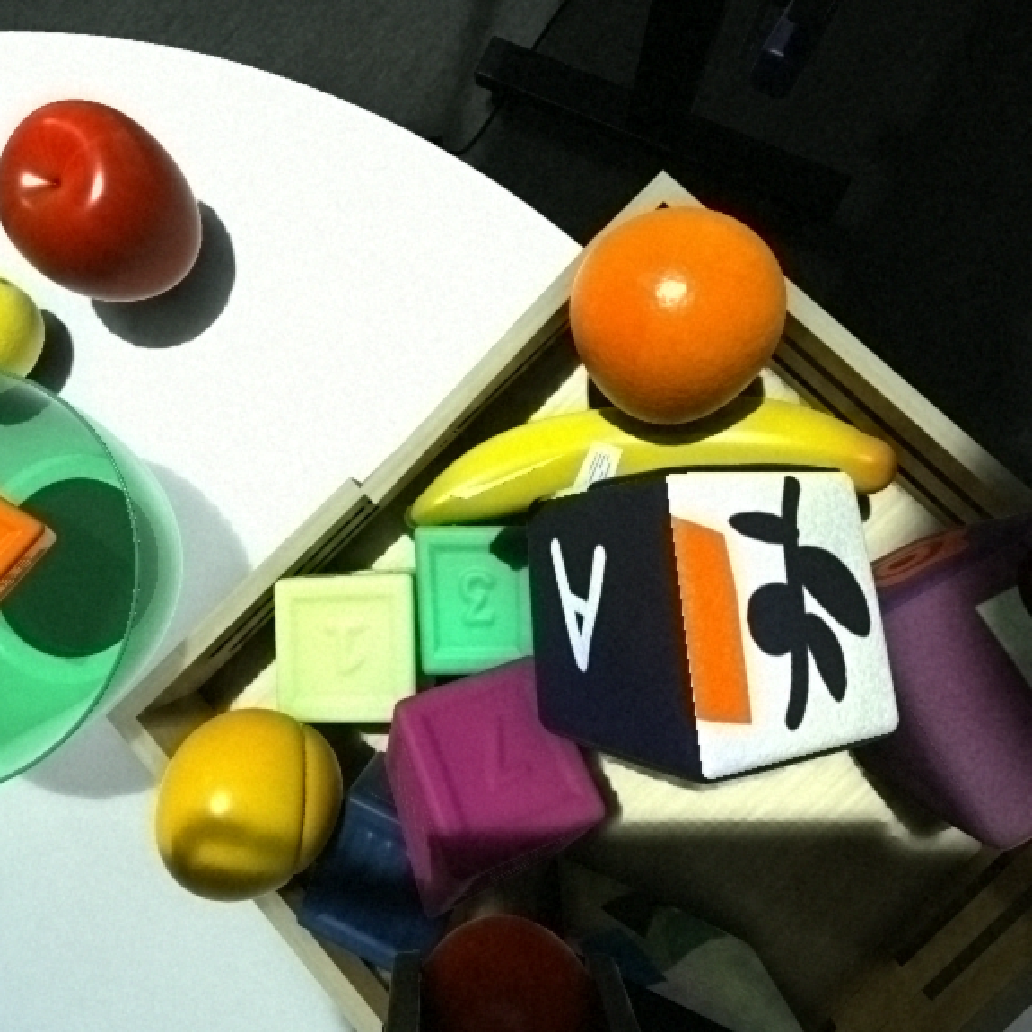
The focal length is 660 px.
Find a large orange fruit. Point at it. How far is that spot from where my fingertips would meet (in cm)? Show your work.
Where the fingertips would meet: pixel (503, 991), depth ≈ 15.6 cm
Large orange fruit: pixel (663, 297), depth ≈ 20.0 cm
Forward = object depth − fingertip depth = 20.0 − 15.6 = 4.4 cm
Right of the fingertips ≈ 5.2 cm
Down from the fingertips ≈ -17.6 cm
Distance = √(forward² + right² + down²) = √(4.4² + 5.2² + (-17.6)²) = 18.9 cm
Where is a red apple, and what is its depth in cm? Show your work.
Pixel: (110, 225)
Opposite edges: (34, 268), (159, 142)
Span in pixels = √((159 − 34)² + (268 − 142)²) = 177 px
Real span ≈ 7.3 cm
Depth = focal length × real span / span in pixels = 660 × 7.3 / 177 = 27.2 cm
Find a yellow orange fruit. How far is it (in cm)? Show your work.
Pixel: (284, 806)
Opposite edges: (167, 767), (324, 846)
Span in pixels = √((324 − 167)² + (846 − 767)²) = 176 px
Real span ≈ 5.9 cm
Depth = focal length × real span / span in pixels = 660 × 5.9 / 176 = 22.1 cm
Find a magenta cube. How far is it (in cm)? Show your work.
Pixel: (492, 794)
Opposite edges: (435, 687), (521, 872)
Span in pixels = √((521 − 435)² + (872 − 687)²) = 204 px
Real span ≈ 6.5 cm
Depth = focal length × real span / span in pixels = 660 × 6.5 / 204 = 21.0 cm
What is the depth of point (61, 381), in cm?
32.8
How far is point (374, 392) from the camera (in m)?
0.31
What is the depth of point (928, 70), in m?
1.03
